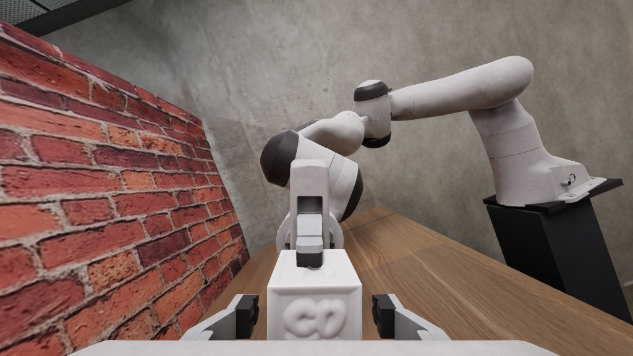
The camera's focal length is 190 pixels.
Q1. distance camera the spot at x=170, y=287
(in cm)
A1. 50.0 centimetres

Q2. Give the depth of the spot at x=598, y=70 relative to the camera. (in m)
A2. 1.042 metres

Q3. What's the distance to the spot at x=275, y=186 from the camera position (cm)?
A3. 106.1 centimetres

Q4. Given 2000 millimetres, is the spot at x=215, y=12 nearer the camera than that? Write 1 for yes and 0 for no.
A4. 1

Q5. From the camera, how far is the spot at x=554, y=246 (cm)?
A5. 46.7 centimetres

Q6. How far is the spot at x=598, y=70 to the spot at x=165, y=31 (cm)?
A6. 243.3 centimetres

